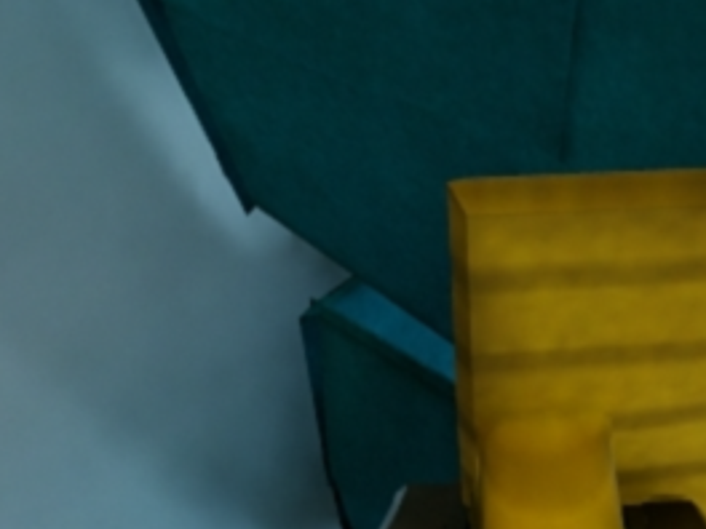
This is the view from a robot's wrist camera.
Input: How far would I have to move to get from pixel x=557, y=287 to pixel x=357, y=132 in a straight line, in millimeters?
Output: 124mm.
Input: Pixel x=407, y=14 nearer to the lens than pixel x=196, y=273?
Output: Yep.
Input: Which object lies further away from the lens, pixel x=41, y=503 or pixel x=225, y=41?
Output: Pixel x=41, y=503.
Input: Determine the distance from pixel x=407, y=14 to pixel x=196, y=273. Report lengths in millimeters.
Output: 149mm.
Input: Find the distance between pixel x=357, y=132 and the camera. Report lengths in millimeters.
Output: 210mm.
